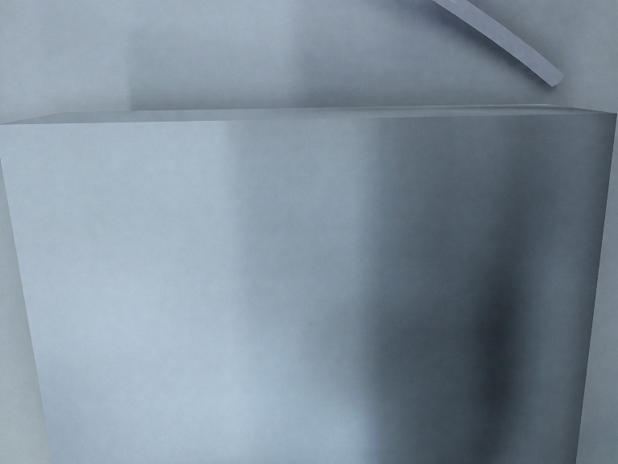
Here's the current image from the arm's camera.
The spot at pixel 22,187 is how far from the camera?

Roughly 6.6 cm.

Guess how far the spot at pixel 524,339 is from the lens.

7.2 cm, roughly.

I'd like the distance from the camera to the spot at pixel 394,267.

6.9 cm from the camera.

